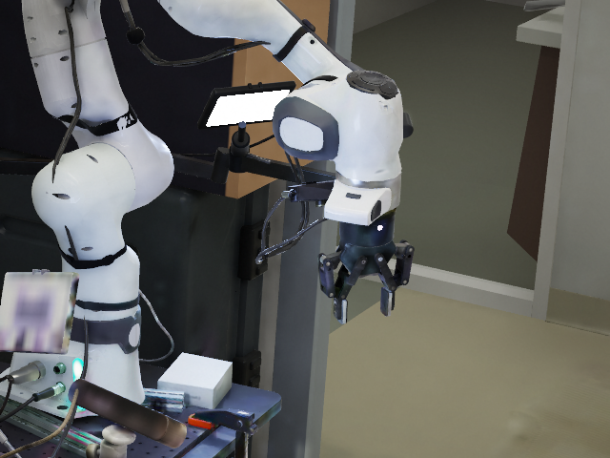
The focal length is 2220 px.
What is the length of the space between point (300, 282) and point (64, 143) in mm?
1580

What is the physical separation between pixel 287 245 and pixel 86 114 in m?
0.342

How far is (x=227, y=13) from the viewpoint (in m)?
2.999

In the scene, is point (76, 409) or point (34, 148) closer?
point (76, 409)

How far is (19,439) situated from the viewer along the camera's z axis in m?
3.217

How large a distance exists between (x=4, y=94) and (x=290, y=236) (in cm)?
67.1

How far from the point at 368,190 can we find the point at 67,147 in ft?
4.740

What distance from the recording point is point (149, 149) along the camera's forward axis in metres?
3.166

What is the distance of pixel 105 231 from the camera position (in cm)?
310.3

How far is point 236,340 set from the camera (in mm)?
4491

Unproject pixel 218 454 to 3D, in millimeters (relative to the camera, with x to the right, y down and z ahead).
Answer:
(-126, 329, 3243)

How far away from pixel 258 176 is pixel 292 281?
454mm

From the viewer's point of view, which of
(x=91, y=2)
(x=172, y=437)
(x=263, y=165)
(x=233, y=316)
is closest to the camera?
(x=172, y=437)

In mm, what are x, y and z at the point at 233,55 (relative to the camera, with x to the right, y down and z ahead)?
(-132, -317, 4075)

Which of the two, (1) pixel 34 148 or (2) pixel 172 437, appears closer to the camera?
(2) pixel 172 437

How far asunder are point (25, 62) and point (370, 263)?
1.445 m

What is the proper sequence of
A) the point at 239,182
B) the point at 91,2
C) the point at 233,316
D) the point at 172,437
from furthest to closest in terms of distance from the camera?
the point at 233,316, the point at 239,182, the point at 91,2, the point at 172,437

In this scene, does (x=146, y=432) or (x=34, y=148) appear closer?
(x=146, y=432)

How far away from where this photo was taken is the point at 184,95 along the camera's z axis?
4.144 m

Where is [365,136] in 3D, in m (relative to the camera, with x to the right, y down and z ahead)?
(0.080, -0.121, 2.929)

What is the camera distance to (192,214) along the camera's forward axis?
165.42 inches

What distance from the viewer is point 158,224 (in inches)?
166.01

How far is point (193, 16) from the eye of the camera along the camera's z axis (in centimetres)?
299.4
